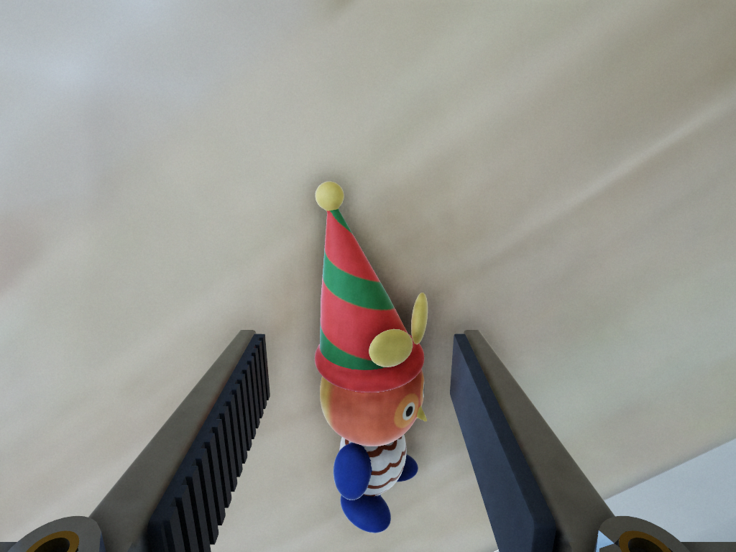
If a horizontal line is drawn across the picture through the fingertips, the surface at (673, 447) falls below it.
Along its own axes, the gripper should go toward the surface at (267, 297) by 1 inch left and 1 inch up.
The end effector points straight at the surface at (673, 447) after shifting 4 inches right and 2 inches down.
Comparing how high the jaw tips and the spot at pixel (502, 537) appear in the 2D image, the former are higher.
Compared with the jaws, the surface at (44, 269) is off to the left.
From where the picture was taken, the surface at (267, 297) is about 5 inches away.
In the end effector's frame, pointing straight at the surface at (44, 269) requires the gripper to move up.
